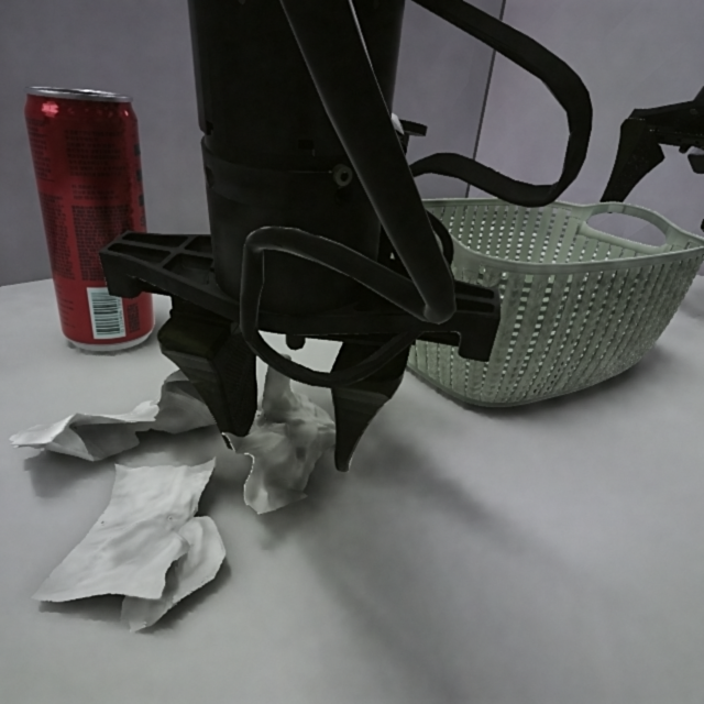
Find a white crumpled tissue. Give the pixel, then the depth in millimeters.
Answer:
(294, 437), 243 millimeters

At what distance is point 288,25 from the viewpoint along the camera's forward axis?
0.12 meters

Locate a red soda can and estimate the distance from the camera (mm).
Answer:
(101, 136), 272 mm

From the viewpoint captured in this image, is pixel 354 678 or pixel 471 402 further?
pixel 471 402

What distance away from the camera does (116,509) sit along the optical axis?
205 millimetres

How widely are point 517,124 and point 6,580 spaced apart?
0.78 meters

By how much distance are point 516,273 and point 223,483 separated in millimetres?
170

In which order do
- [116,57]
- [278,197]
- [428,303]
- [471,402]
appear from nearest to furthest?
[428,303] → [278,197] → [471,402] → [116,57]

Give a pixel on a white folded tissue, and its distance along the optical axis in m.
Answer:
[154,540], 0.181 m

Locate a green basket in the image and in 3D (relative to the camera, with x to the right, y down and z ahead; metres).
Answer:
(649,295), at (0.176, -0.034, 0.305)

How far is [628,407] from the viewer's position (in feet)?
1.07

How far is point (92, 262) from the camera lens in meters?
0.30

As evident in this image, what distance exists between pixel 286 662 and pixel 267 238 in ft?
0.43

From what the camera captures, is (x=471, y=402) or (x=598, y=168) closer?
(x=471, y=402)

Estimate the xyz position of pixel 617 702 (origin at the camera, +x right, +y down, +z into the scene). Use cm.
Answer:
(8.2, 10.9, 16.0)

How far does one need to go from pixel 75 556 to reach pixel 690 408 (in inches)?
13.82

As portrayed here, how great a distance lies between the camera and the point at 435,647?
17.0 cm

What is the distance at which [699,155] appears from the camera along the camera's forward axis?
487 millimetres

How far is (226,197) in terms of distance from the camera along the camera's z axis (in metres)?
0.15

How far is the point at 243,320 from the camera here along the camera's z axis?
0.503ft

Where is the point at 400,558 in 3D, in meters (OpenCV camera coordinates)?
(0.019, 0.081, 0.202)
